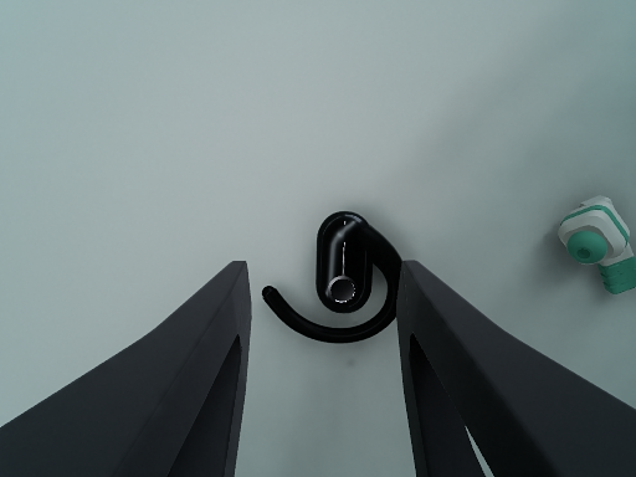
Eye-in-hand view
Tell me whether the spot at pixel column 308, row 329 is closer to the camera than the spot at pixel column 598, row 237. Reply YES or NO.
NO
The small white earbud near column 591, row 229 and the spot at pixel column 41, row 465: which one is nearer to the camera?
the spot at pixel column 41, row 465
From the viewpoint of this shot, is the black ear hook earbud near column 345, row 290 under 8 centimeters away? Reply YES or NO.
NO
camera to the spot at pixel column 619, row 247 distance pls
12.2 centimeters
Could you figure out which of the spot at pixel column 601, row 220 and the spot at pixel column 545, row 422 is farther away?
the spot at pixel column 601, row 220
